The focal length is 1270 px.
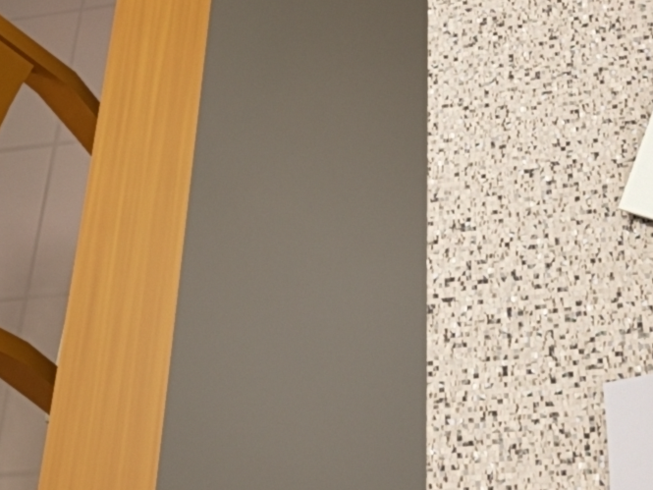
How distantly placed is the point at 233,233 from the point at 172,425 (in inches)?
6.54

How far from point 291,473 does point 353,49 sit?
14.87 inches

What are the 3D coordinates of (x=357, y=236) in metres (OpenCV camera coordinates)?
(0.025, -0.007, 0.997)

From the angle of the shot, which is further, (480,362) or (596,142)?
(596,142)

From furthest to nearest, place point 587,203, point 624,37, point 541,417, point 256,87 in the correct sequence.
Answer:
point 256,87, point 624,37, point 587,203, point 541,417

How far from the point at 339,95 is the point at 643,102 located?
0.253m

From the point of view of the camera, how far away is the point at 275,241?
40.04 inches

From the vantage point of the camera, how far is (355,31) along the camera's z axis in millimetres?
1098

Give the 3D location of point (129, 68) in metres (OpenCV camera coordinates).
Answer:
(-0.178, -0.160, 1.153)

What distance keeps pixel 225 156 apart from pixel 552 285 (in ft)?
1.009

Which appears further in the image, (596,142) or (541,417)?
(596,142)

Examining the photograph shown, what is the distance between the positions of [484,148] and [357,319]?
0.171 m

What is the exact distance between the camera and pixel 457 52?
1.055m

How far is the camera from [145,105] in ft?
3.692

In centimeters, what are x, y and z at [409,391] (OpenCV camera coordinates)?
(6.0, 10.6, 92.1)

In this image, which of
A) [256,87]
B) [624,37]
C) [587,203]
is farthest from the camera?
[256,87]

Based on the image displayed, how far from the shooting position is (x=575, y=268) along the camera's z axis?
92.9cm

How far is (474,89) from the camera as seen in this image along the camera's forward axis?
1.032m

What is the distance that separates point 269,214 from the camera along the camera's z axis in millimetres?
1031

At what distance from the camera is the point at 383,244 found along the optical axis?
0.987 metres

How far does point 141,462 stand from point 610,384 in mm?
351

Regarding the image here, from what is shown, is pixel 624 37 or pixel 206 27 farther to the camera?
pixel 206 27

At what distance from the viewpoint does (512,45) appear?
1.043 meters
